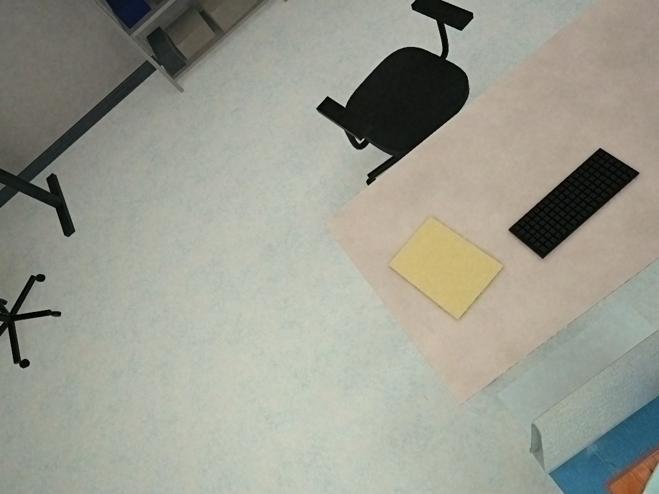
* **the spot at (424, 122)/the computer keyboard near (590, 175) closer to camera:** computer keyboard near (590, 175)
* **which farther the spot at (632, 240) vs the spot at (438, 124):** spot at (438, 124)
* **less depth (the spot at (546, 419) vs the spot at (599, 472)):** spot at (546, 419)
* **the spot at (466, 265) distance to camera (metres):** 1.35
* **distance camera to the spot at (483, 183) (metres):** 1.42
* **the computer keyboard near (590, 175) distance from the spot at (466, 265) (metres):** 0.44
